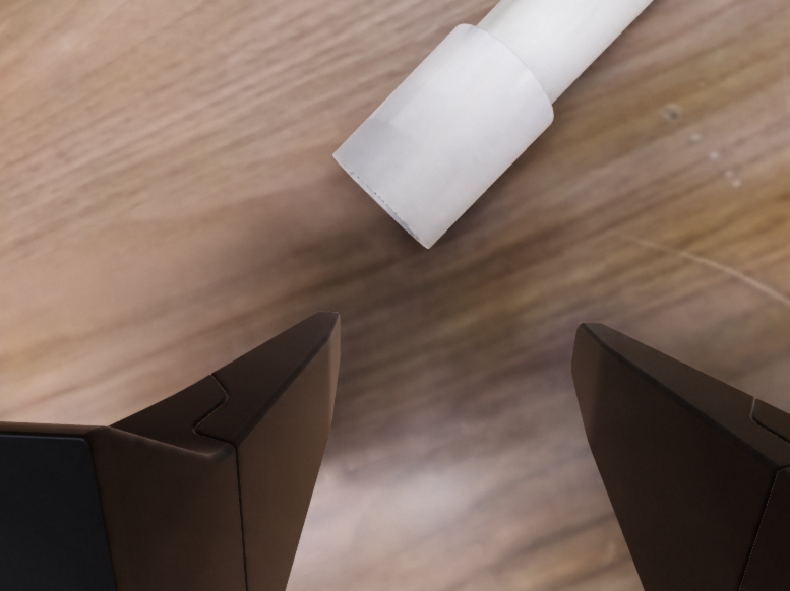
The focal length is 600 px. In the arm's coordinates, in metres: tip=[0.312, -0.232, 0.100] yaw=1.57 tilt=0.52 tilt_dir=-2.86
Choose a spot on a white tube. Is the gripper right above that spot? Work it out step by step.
White tube: pixel (474, 96)
Where the gripper would land: (466, 345)
Error right in the picture ≈ 0.001 m
Error up in the picture ≈ 0.055 m
Picture right, in the arm's axes = (cos(yaw), sin(yaw)) = (cos(1.57), sin(1.57)) = (0.001, 1.000)
Picture up, in the arm's axes = (-sin(yaw), cos(yaw)) = (-1.000, 0.001)
Move = error right × picture right + error up × picture up = 0.001 × (0.001, 1.000) + 0.055 × (-1.000, 0.001) = (-0.055, 0.001) m
Target = tip + move = (0.312, -0.232) + (-0.055, 0.001) = (0.257, -0.231) m
Distance to move = √((-0.055)² + 0.001²) = 0.055 m
Lined up (within 0.02 m)? 0.055 ≥ 0.02, so no
